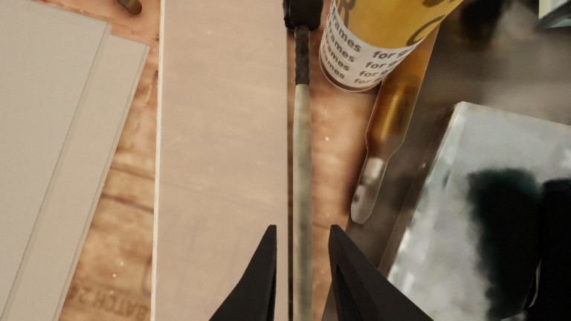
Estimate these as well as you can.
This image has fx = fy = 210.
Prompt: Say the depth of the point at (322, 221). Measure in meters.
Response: 0.132 m

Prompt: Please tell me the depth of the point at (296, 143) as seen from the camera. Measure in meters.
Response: 0.123 m

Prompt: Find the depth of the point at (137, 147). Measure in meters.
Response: 0.136 m

